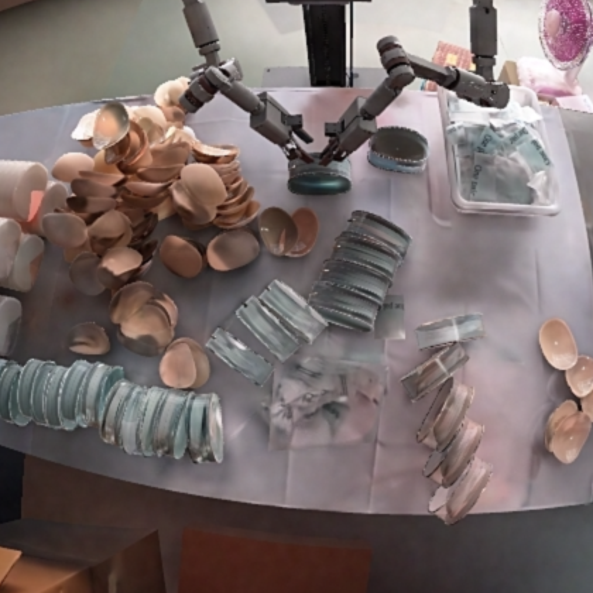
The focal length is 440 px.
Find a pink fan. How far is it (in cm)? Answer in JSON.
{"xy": [569, 38], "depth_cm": 108.4}
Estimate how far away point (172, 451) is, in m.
0.896
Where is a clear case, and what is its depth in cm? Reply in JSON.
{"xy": [369, 230], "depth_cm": 97.2}
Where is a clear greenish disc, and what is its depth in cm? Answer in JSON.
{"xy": [99, 374], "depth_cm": 97.3}
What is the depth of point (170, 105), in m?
1.222
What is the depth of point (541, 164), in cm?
94.5
